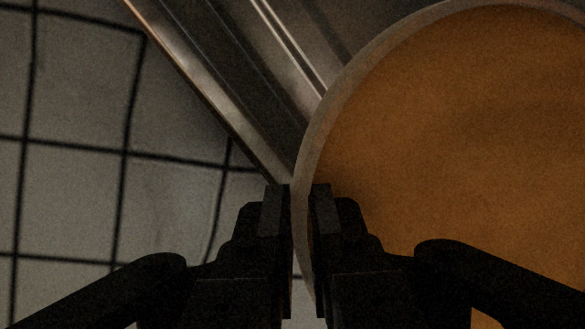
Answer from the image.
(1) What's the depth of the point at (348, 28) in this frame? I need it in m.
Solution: Approx. 0.222 meters
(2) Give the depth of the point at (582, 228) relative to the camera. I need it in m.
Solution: Approx. 0.176 meters
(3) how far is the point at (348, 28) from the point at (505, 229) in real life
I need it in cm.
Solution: Approx. 10.3 centimeters
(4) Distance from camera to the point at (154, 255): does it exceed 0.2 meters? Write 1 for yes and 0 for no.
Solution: 0
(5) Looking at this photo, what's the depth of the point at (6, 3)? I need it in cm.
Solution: Approx. 19.2 centimeters
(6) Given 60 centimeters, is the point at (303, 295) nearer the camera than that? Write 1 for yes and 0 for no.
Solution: 1
